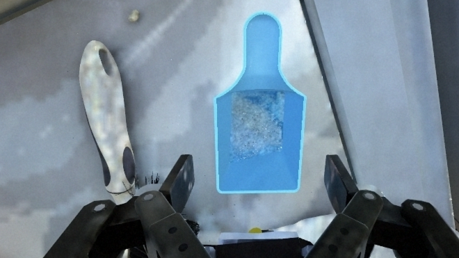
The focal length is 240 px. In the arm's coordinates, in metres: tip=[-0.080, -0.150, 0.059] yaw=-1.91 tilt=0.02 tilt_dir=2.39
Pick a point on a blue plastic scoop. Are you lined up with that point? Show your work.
Blue plastic scoop: pixel (266, 156)
Going straight down, the gripper lands at: (260, 129)
Offset right in the picture: about 0.006 m
Offset up in the picture: about -0.023 m
Picture right, in the arm's axes = (cos(yaw), sin(yaw)) = (cos(-1.91), sin(-1.91)) = (-0.333, -0.943)
Picture up, in the arm's axes = (-sin(yaw), cos(yaw)) = (0.943, -0.333)
Move = offset right * picture right + offset up * picture up = 0.006 * (-0.333, -0.943) + (-0.023) * (0.943, -0.333) = (-0.024, 0.002) m
Target = tip + move = (-0.080, -0.150) + (-0.024, 0.002) = (-0.104, -0.148) m
Length of the move = sqrt((-0.024)^2 + 0.002^2) = 0.024 m
Lined up (within 0.02 m)? 0.024 >= 0.02, so no
